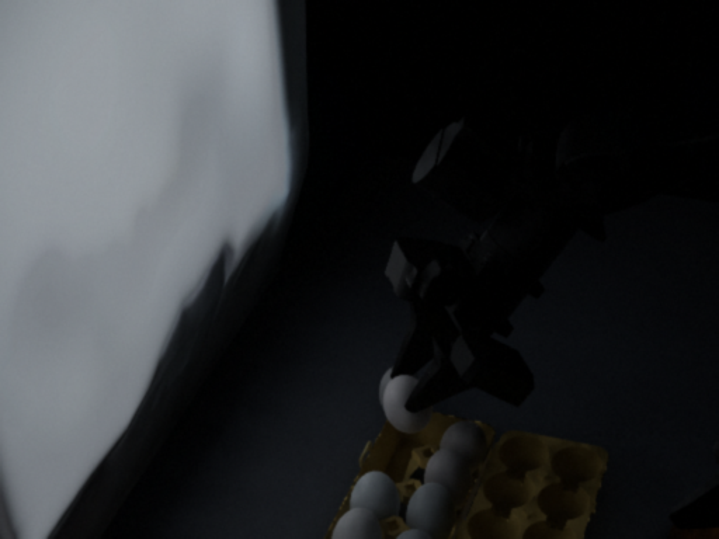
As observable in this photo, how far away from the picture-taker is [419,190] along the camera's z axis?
1555 millimetres

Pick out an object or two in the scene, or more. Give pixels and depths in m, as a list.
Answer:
- white egg (402,389): 1.146 m

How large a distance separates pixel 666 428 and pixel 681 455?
35 millimetres

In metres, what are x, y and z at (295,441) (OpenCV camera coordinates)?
(-0.056, 0.151, 1.235)

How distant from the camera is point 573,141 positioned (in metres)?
1.053

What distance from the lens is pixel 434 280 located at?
1057mm

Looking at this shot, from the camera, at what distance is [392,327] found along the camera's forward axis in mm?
1358

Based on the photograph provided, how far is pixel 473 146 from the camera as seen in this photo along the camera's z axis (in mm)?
1065

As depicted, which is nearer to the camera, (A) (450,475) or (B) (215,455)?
(A) (450,475)

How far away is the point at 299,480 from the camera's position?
1195 mm

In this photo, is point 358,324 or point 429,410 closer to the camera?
point 429,410

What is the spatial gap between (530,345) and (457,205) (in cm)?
28.7

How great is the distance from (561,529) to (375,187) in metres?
0.568

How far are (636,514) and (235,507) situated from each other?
1.082 feet

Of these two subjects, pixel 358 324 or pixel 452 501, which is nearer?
pixel 452 501

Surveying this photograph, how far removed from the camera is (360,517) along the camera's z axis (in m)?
1.079

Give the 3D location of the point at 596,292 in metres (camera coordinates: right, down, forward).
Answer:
(0.233, 0.023, 1.388)

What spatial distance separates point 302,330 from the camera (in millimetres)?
1362
